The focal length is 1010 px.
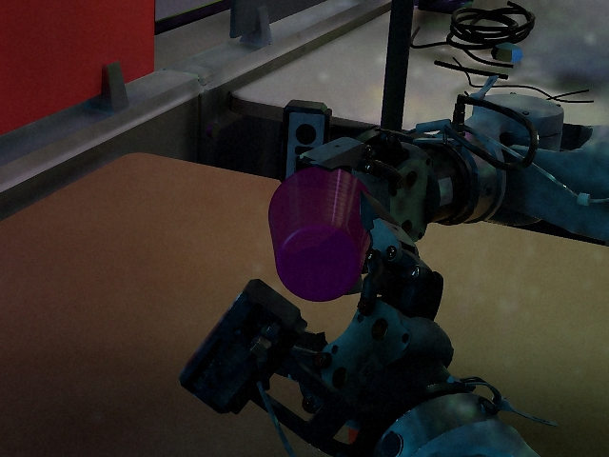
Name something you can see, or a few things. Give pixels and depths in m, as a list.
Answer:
- purple plastic cup (329, 208): 0.658 m

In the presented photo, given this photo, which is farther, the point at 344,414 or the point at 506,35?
the point at 506,35

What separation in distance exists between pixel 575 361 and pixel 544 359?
1.22 inches

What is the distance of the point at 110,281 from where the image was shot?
1.120 metres

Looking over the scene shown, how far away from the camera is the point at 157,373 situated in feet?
3.119

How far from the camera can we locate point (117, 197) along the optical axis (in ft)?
4.421

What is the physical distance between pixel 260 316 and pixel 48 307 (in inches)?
23.43

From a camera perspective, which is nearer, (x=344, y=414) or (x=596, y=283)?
(x=344, y=414)

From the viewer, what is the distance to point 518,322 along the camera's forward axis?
1.094 meters

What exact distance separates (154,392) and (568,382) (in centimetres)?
39.8

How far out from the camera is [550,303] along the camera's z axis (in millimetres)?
1142

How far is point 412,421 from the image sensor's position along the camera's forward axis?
517mm

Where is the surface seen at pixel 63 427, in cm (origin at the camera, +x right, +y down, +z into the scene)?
(-20.5, 16.9, 86.2)

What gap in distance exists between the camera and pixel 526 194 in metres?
0.821

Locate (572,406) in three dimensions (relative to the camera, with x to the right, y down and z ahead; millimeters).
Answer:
(250, 166, 946)

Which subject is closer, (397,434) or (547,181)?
(397,434)

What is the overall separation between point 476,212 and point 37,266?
557mm

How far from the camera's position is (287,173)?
2.727 ft
